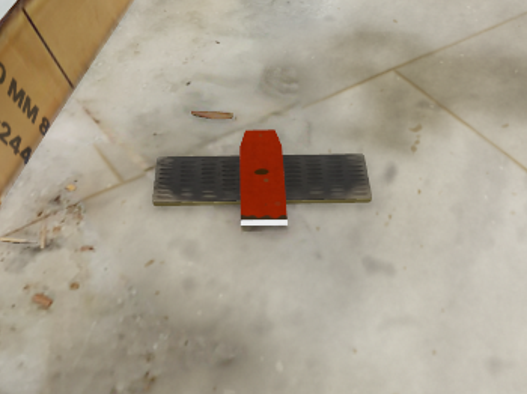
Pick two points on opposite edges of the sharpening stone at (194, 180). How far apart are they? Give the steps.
Real size: about 6.7 cm
Edges: (153, 181), (240, 180)
Size in the image = sqrt((240 - 153)^2 + (181 - 180)^2) = 87 px
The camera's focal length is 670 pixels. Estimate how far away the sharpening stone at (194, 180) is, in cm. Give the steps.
Distance from the camera = focal length * real size / size in the image = 670 * 6.7 / 87 = 51.6 cm
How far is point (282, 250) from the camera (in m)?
0.476
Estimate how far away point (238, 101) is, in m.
0.588
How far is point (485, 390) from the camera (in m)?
0.406
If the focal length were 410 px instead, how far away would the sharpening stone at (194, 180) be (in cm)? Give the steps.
Distance from the camera = focal length * real size / size in the image = 410 * 6.7 / 87 = 31.6 cm
